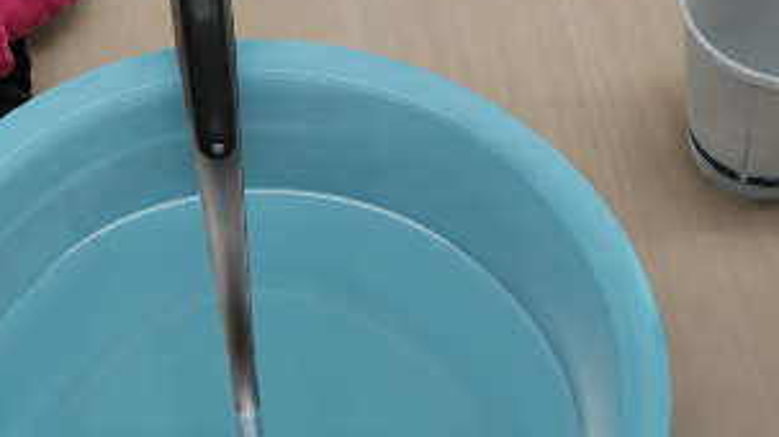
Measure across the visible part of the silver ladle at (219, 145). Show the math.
True size ≈ 1.6 cm
Opposite edges: (193, 149), (241, 143)
Size in the image = √((241 - 193)² + (149 - 143)²) = 48 px
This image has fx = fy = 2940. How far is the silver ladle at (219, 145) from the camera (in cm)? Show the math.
Depth = focal length · true size / size in the image = 2940 · 1.6 / 48 = 98.0 cm
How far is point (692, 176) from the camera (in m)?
1.09
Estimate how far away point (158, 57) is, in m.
1.00
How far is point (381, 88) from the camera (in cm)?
99.2
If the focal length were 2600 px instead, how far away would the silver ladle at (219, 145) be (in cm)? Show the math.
Depth = focal length · true size / size in the image = 2600 · 1.6 / 48 = 86.7 cm
